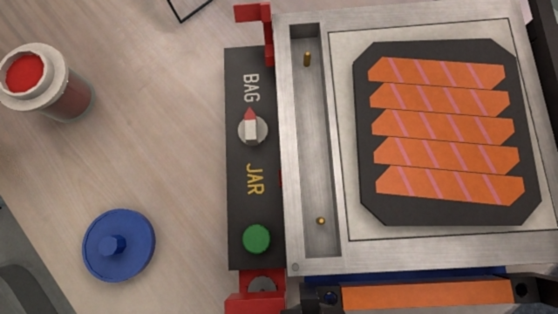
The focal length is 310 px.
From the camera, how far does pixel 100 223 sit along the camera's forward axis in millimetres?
309

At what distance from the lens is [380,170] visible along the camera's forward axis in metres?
0.23

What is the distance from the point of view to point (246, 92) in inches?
11.94

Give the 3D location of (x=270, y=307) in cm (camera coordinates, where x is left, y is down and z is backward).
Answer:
(0.6, 10.7, -22.0)

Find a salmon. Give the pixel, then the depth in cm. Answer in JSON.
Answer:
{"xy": [458, 106], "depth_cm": 23.5}

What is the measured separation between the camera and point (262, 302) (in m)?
0.22

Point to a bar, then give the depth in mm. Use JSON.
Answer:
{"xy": [418, 292], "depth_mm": 227}

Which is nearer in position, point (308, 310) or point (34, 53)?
point (308, 310)

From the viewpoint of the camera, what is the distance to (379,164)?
229 mm

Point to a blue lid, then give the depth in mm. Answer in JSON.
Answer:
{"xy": [126, 252], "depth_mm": 302}

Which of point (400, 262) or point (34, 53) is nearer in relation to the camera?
point (400, 262)

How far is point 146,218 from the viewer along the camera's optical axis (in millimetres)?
315

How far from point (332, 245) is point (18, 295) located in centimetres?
70.0

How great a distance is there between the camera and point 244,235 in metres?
0.27

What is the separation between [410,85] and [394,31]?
0.171ft

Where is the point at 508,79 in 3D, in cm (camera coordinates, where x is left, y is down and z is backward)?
(-17.7, -5.9, -23.7)

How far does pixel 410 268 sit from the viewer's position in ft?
0.72

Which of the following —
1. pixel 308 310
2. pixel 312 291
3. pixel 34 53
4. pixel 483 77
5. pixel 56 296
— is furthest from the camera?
pixel 56 296

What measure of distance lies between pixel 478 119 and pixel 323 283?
17.2 cm

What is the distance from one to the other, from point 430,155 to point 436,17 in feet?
0.40

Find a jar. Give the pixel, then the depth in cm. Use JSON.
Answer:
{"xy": [66, 98], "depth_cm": 31.0}
